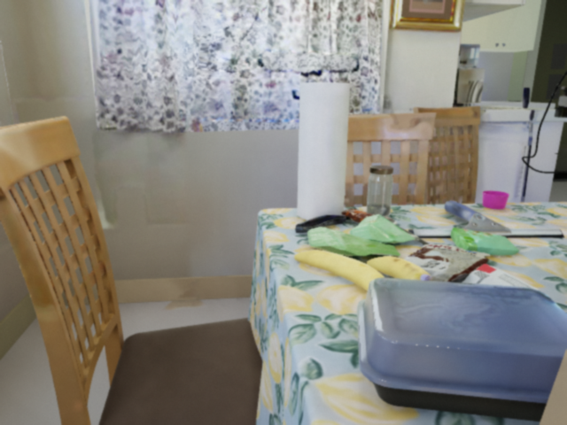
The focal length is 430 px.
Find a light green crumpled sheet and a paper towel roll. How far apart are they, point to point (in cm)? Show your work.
Light green crumpled sheet: pixel (386, 231), depth ≈ 77.1 cm
Paper towel roll: pixel (314, 154), depth ≈ 86.1 cm
Offset in the image plane ≈ 19.7 cm
Depth offset = 86.1 - 77.1 = 9.0 cm
Straight-line distance = √(offset in the image plane² + depth offset²) = √(19.7² + 9.0²) = 21.7 cm
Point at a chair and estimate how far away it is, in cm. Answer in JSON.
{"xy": [193, 370], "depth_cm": 88.3}
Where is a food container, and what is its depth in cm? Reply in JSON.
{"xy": [425, 399], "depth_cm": 36.0}
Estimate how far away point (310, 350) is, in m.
0.46
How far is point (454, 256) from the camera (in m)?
0.67
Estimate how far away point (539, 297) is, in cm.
42.5
